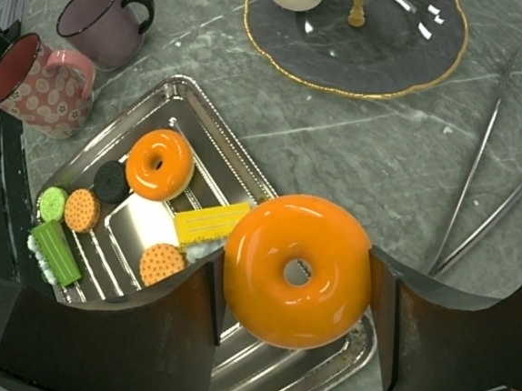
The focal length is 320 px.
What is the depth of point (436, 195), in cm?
27.8
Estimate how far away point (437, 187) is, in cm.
28.0
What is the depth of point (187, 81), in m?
0.309
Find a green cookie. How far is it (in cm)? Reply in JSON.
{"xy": [51, 202], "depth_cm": 28.7}
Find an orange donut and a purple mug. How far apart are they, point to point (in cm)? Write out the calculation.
Orange donut: pixel (306, 326), depth: about 12.7 cm
Purple mug: pixel (89, 30), depth: about 26.0 cm
Gap across the image: about 32.0 cm
Depth gap = 26.0 - 12.7 = 13.3 cm
Distance = sqrt(gap across the image^2 + depth gap^2) = sqrt(32.0^2 + 13.3^2) = 34.7 cm
